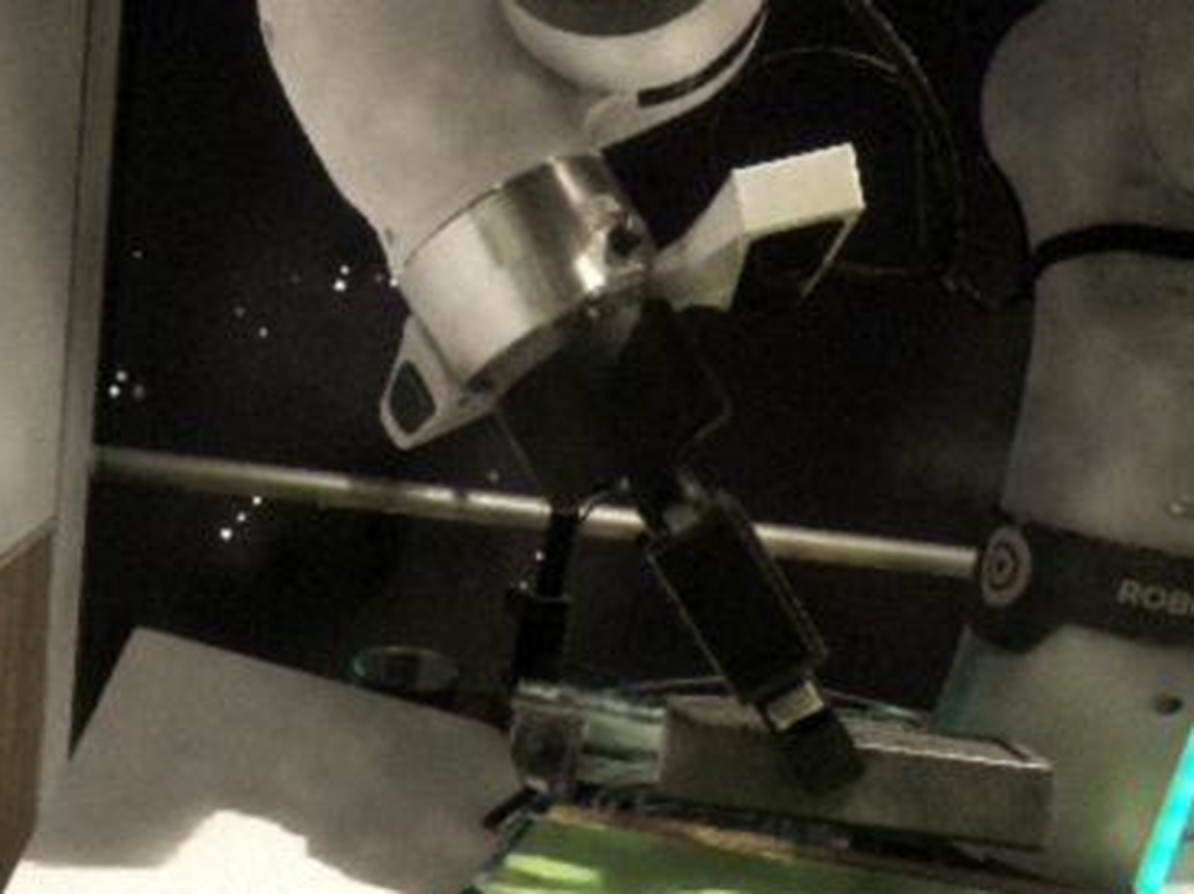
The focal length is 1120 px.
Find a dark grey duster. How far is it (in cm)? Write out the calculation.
Location: (935, 798)
Endpoints: (661, 747), (1053, 799)
Apparent span = sqrt((1053 - 661)^2 + (799 - 747)^2) = 395 px
Physical span: about 12.6 cm
Distance from the camera = focal length * physical span / apparent span = 1120 * 12.6 / 395 = 35.7 cm
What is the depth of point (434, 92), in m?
0.37
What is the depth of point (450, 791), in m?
0.51
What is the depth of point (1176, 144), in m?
0.43
